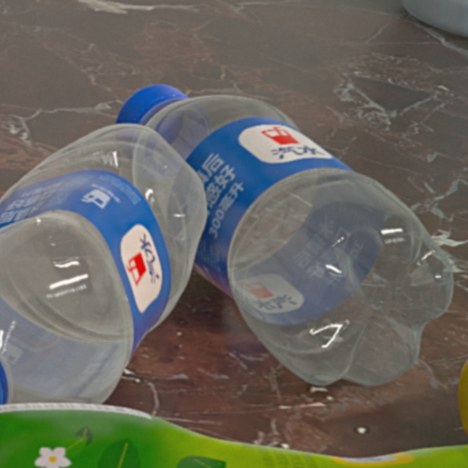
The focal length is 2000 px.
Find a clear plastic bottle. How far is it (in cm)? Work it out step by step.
Position in the image: (331, 272)
Edge pixels: (226, 293), (350, 168)
Apparent size = √((350 − 226)² + (293 − 168)²) = 176 px
Actual size ≈ 5.5 cm
Depth = focal length × actual size / apparent size = 2000 × 5.5 / 176 = 62.5 cm
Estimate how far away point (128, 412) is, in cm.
42.0
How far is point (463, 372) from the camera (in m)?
0.574
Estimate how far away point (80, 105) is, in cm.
82.0
